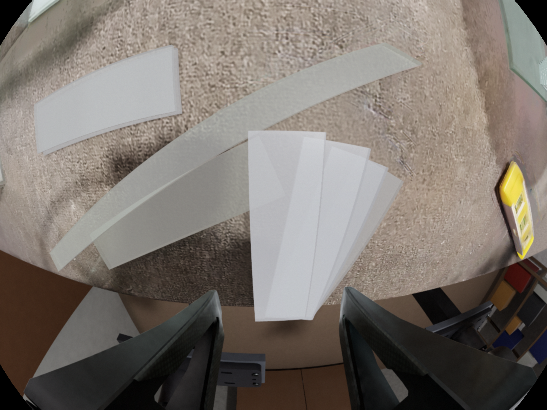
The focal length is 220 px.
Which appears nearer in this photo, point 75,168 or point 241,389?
point 75,168

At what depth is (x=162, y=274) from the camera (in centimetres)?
16.2

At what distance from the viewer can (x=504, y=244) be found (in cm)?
18.3

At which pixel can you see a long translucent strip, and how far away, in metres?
(230, 129), 0.115 metres

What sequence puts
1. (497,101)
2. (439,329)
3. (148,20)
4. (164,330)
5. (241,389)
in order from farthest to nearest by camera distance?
(241,389) → (439,329) → (497,101) → (148,20) → (164,330)

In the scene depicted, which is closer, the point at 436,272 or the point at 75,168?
the point at 75,168

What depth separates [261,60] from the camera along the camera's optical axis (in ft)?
0.356

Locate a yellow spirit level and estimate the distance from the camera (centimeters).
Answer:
(517, 194), 13.5 centimeters

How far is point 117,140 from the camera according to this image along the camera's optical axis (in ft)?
0.391

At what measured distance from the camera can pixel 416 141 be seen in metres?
0.130

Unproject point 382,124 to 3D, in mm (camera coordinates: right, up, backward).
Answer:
(72, 53, -125)

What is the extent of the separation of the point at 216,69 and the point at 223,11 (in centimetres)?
4.1

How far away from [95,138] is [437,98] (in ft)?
0.837

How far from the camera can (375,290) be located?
0.593ft

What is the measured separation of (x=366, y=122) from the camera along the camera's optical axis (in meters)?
0.125

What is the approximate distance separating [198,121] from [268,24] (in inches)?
2.92

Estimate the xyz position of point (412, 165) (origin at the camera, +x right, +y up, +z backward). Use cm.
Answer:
(10.3, 2.9, -13.7)

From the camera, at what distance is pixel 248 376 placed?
8.67 inches

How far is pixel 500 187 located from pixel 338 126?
20.4 centimetres
